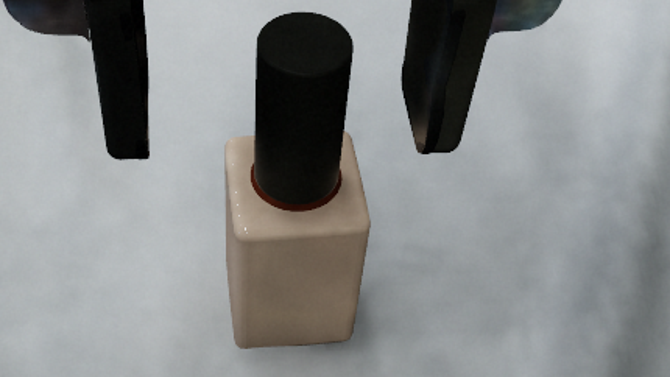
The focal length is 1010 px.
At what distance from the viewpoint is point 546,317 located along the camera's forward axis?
23.6 centimetres

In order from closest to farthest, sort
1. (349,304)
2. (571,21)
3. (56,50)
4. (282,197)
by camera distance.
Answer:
1. (282,197)
2. (349,304)
3. (56,50)
4. (571,21)

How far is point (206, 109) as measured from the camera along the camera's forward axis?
27.1cm

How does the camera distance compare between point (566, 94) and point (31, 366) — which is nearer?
point (31, 366)

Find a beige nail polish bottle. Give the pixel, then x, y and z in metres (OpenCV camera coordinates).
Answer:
(303,253), at (-0.006, 0.013, 0.198)

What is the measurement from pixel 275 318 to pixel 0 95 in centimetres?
11.0

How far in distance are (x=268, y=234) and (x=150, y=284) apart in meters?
0.053

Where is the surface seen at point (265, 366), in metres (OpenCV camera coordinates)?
(-0.015, 0.039, 0.221)

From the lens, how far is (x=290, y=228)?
7.61 inches

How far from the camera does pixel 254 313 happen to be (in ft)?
0.696

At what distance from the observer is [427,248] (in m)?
0.247

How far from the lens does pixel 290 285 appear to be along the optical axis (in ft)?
0.676

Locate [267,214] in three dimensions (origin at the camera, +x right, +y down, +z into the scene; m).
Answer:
(-0.013, 0.005, 0.194)

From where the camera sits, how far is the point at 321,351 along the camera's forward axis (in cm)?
22.6

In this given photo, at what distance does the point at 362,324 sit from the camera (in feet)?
0.761

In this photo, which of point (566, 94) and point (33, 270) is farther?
point (566, 94)

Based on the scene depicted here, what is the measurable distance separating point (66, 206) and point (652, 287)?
0.463ft

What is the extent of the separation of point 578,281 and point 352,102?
0.081m
